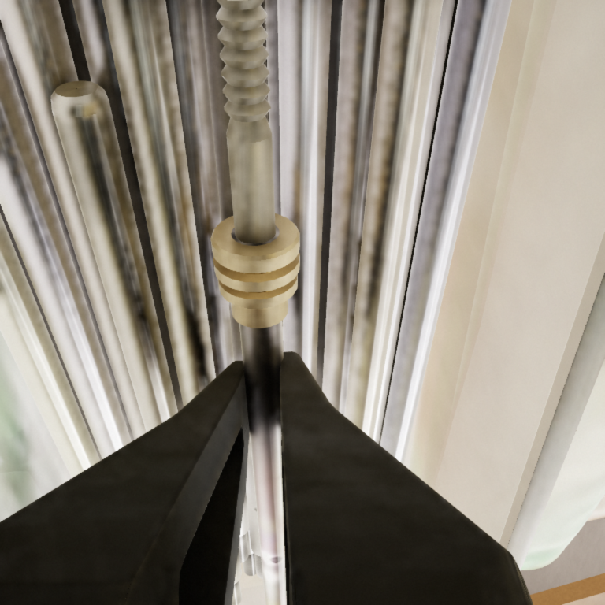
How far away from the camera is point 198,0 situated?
81mm

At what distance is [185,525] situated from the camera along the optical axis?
0.224 ft

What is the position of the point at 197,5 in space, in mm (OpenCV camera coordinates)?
(-15, -41, 81)

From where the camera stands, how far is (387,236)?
10.4 centimetres

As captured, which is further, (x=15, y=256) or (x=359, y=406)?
(x=359, y=406)

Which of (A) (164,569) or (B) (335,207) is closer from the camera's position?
(A) (164,569)

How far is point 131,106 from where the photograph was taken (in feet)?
0.266

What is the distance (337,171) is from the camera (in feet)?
0.339

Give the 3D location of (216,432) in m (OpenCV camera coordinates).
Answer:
(-0.013, 0.019, 0.085)

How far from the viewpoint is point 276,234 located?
95mm

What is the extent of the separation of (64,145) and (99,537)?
0.055 m

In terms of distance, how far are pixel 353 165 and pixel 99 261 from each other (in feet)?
0.153

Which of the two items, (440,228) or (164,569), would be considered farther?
(440,228)

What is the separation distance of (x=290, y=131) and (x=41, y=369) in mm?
71

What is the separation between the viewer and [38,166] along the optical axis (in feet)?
0.308

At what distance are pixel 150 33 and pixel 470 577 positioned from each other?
7.2 cm

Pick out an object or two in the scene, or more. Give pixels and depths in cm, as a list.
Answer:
- silver rod (254, 250): 9.1 cm

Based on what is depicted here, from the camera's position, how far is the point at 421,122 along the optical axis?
0.091m
